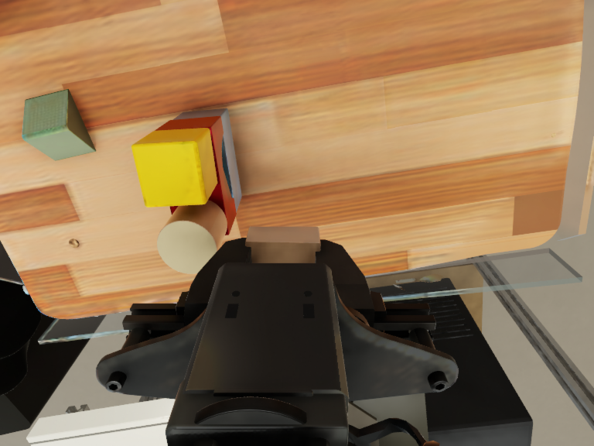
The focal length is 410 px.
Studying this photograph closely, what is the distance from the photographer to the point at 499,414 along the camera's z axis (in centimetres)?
48.0

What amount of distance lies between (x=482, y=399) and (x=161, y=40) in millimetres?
516

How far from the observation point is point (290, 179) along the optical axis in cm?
27.5

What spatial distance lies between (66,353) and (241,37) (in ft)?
1.590

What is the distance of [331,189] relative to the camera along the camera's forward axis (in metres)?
0.278

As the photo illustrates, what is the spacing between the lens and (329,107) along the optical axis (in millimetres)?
254

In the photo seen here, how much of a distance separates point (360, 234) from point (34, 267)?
0.798 feet

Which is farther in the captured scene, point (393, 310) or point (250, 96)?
point (250, 96)

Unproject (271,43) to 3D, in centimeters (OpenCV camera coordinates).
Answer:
(-1.5, -10.4, 23.9)

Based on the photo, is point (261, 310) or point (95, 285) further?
point (95, 285)

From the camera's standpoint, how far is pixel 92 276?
310mm

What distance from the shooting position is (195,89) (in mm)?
251

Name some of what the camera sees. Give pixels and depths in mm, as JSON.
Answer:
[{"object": "yellow block", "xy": [168, 183], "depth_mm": 183}, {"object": "green triangular block", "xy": [60, 125], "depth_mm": 242}, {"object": "red arch", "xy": [221, 196], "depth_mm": 217}]

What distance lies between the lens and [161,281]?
1.021 feet

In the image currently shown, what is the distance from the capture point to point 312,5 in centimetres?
23.1

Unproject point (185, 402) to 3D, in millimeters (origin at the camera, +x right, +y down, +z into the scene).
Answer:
(-18, 29, 67)

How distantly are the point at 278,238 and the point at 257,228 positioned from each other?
0.012 metres

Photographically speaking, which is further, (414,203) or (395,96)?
(414,203)
